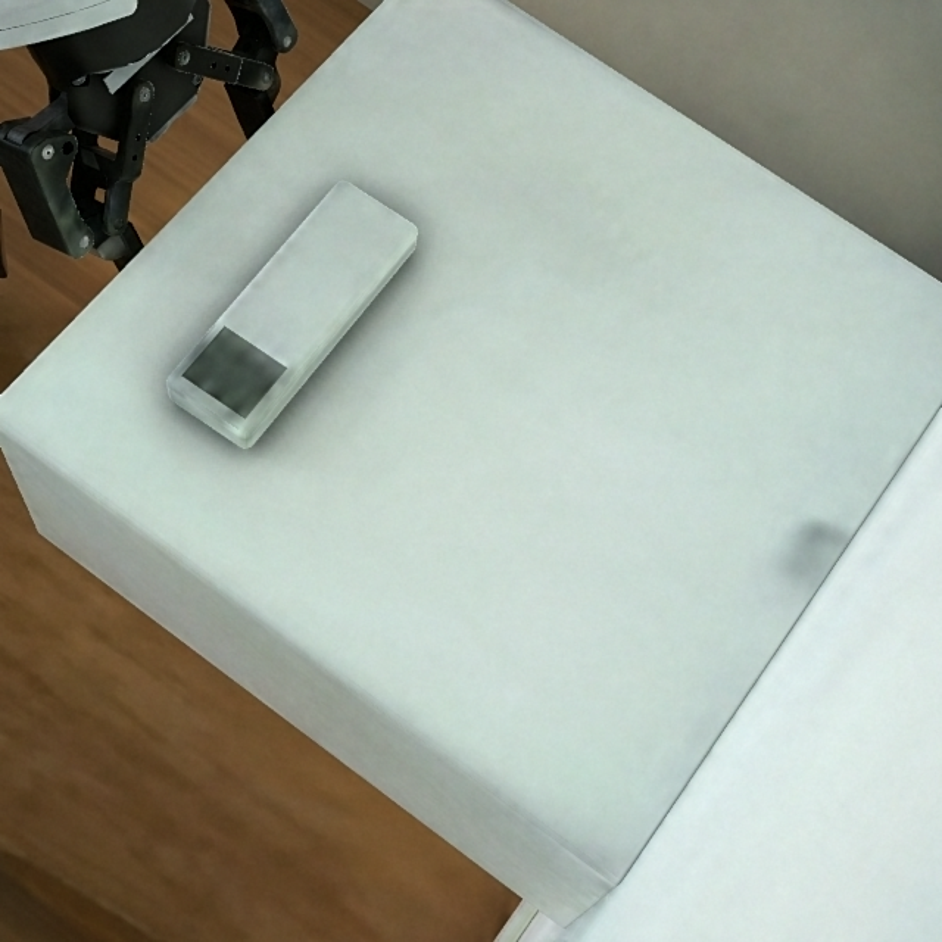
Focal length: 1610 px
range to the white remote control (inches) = 26
